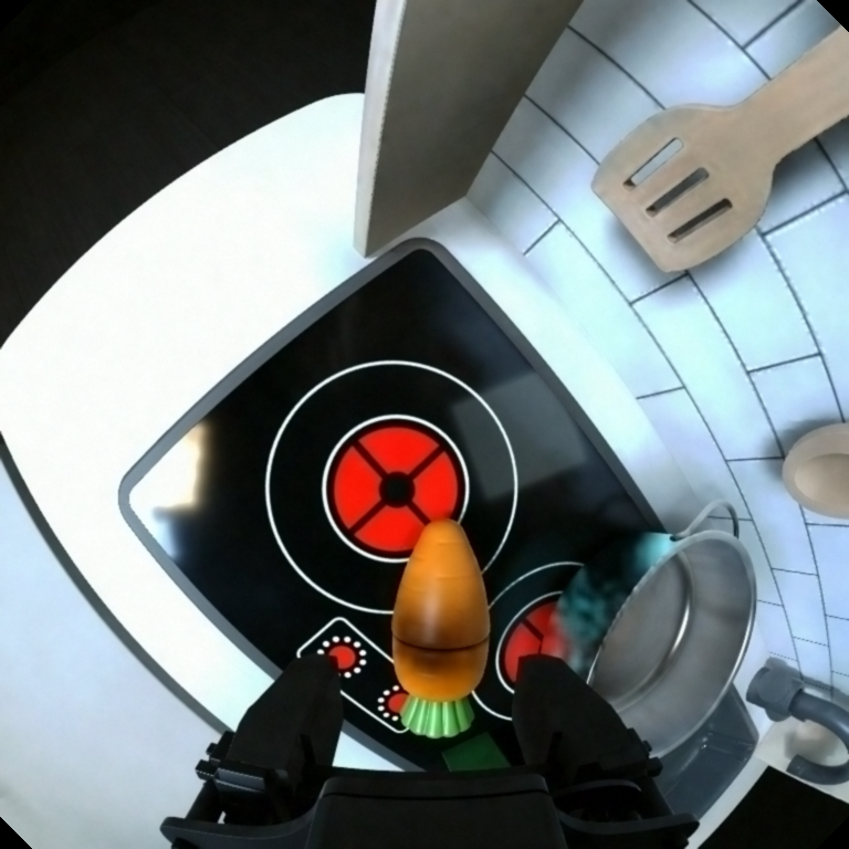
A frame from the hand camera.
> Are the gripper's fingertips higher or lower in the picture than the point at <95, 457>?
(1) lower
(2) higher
1
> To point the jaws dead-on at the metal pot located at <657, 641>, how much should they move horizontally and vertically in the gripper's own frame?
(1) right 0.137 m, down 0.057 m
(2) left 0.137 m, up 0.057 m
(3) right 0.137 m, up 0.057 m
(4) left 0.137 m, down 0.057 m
1
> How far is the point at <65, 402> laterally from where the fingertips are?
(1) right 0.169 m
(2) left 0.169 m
2
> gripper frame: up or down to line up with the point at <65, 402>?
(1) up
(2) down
1
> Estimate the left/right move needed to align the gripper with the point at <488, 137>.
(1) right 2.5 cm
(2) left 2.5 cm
1
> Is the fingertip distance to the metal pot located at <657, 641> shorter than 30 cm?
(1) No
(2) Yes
2
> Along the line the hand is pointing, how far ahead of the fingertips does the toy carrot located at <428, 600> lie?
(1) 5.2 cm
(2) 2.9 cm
2
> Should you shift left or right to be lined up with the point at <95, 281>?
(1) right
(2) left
2
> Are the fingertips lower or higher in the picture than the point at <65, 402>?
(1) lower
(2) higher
1
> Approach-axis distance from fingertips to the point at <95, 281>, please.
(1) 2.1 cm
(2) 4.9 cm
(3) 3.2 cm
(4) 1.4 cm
2
